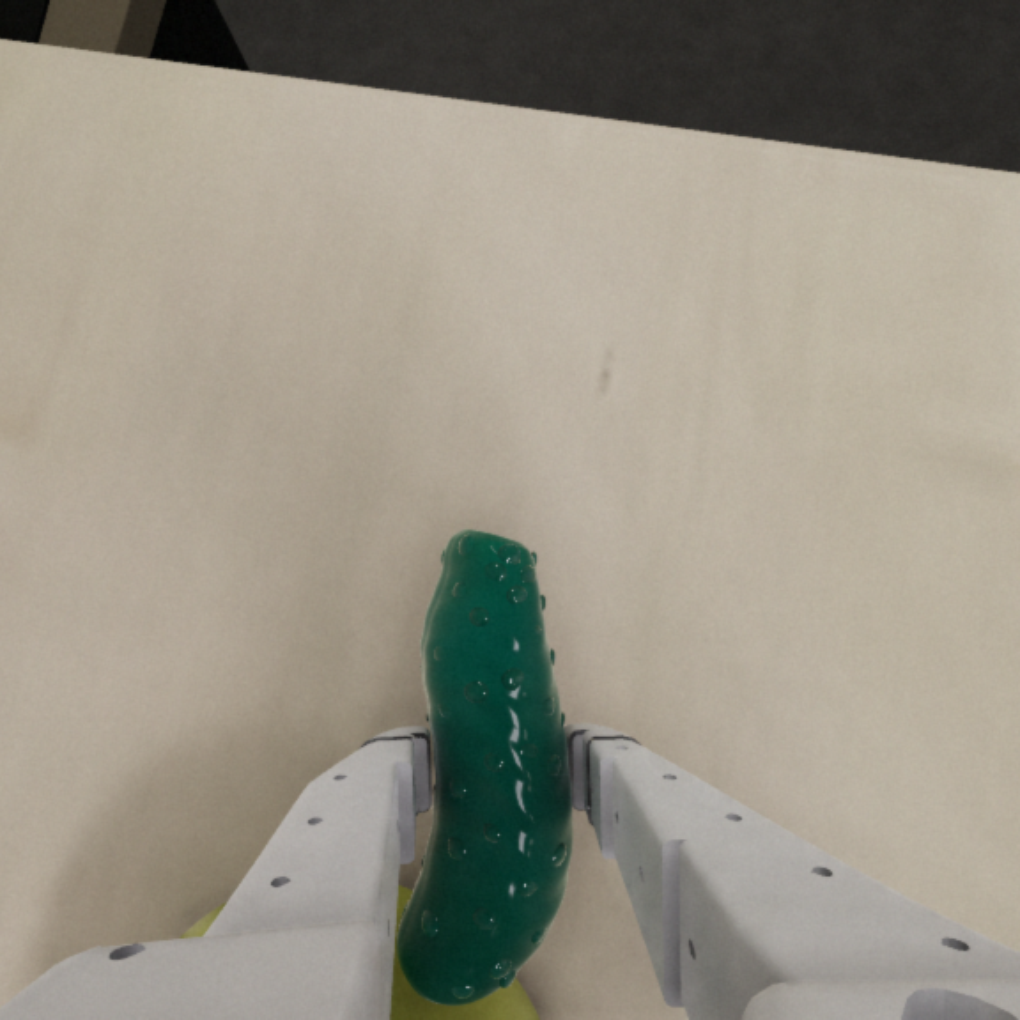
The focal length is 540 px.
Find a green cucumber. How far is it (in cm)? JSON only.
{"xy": [471, 638], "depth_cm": 7.6}
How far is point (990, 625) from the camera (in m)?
0.12
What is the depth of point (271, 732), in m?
0.12
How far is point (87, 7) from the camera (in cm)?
24.4
